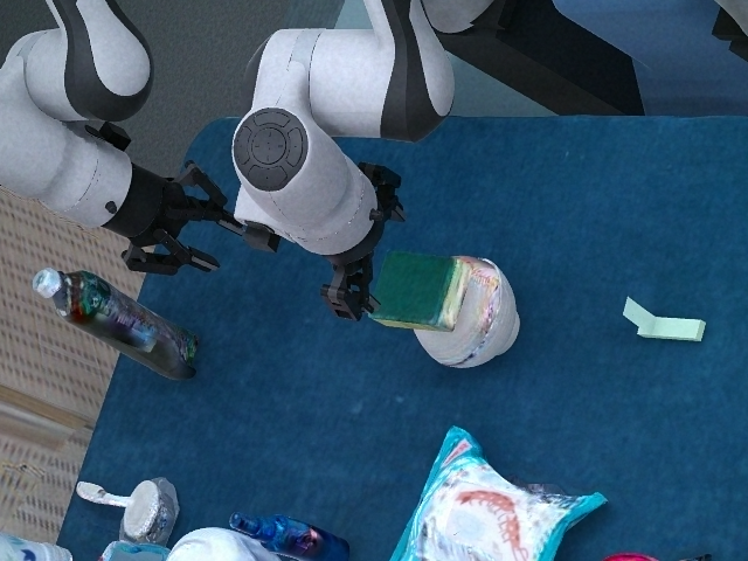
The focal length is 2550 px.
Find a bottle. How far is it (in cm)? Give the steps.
Pixel: (149, 339)
Endpoints: (106, 343), (132, 299)
Apparent span = √((132 - 106)² + (343 - 299)²) = 51 px
True span ≈ 6.1 cm
Distance = focal length × true span / apparent span = 2550 × 6.1 / 51 = 305.0 cm
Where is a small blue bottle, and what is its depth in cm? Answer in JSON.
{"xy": [311, 544], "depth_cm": 266.6}
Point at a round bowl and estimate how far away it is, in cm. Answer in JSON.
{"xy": [508, 317], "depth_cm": 259.6}
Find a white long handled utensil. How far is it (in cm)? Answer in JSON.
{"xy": [147, 506], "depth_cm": 293.7}
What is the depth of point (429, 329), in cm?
256.8
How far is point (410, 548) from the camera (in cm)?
257.3
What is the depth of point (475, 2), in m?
2.84
